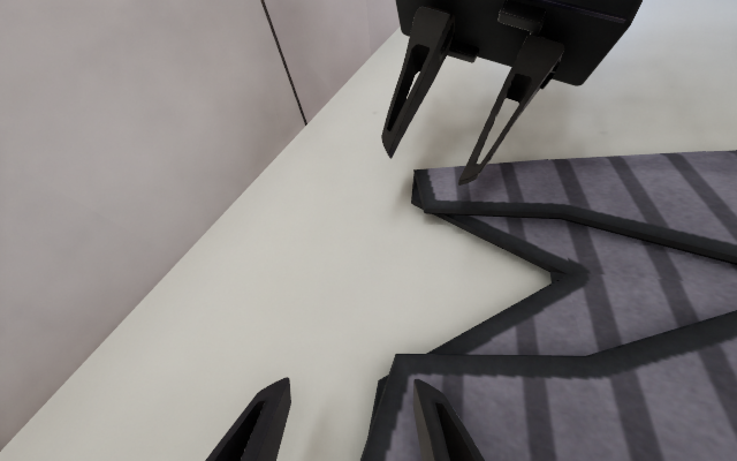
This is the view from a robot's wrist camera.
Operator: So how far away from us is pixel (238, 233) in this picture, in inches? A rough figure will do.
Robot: ~8 inches
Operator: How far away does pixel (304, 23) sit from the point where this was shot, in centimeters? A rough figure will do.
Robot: ~27 centimeters
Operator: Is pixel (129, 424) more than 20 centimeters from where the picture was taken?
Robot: No
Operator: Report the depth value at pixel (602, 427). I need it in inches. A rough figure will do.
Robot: ~4 inches
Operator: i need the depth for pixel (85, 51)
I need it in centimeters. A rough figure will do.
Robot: ~14 centimeters
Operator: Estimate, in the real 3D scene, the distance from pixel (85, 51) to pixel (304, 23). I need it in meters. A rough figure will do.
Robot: ~0.18 meters
